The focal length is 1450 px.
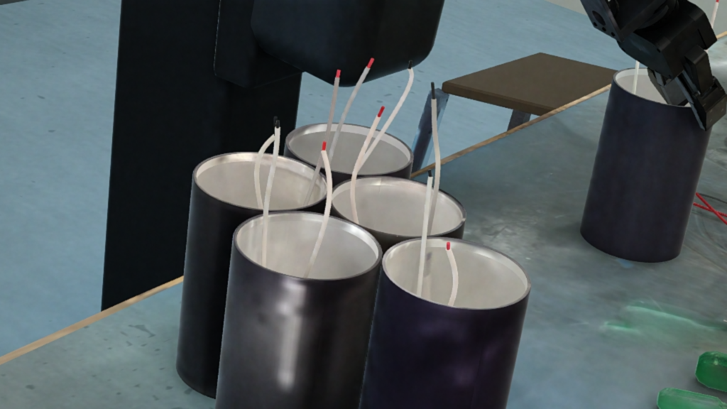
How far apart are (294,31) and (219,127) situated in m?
0.189

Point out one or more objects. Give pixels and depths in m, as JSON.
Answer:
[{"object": "dark cylinder", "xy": [622, 194], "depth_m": 1.415}]

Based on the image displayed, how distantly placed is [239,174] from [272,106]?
1.919 feet

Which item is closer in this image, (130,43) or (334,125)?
(334,125)

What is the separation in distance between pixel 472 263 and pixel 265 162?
7.71 inches

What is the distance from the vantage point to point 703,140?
4.591 ft

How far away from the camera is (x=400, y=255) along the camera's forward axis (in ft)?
3.385

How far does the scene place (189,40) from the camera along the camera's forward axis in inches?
64.84

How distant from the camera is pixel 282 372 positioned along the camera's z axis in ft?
3.257

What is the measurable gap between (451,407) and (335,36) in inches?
23.75

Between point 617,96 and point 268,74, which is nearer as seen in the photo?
point 617,96

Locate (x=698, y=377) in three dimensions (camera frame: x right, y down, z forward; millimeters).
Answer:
(283, 146, 1227)

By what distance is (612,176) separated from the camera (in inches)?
55.81

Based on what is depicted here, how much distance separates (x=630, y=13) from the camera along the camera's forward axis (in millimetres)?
1266

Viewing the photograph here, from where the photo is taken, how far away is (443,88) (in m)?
2.653

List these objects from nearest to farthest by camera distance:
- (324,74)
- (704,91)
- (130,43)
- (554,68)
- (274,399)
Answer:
(274,399) < (704,91) < (324,74) < (130,43) < (554,68)

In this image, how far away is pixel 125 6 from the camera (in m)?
1.693

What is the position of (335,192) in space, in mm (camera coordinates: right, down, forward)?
(-21, -9, 1099)
